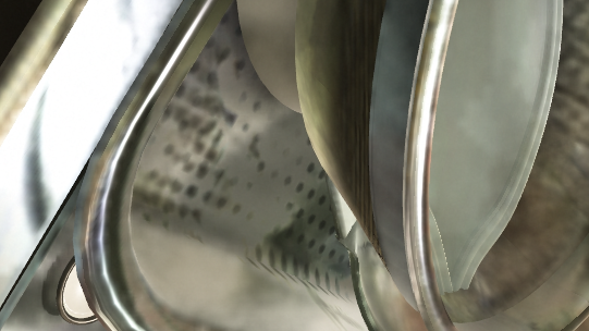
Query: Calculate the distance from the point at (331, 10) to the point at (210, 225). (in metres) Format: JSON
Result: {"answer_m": 0.109}
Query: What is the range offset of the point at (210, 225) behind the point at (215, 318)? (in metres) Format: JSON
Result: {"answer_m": 0.054}
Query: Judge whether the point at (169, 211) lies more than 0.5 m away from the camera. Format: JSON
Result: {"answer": false}
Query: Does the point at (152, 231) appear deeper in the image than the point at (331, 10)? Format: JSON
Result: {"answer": true}
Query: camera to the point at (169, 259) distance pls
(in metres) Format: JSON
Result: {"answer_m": 0.224}
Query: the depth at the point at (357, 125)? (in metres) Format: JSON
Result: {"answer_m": 0.160}
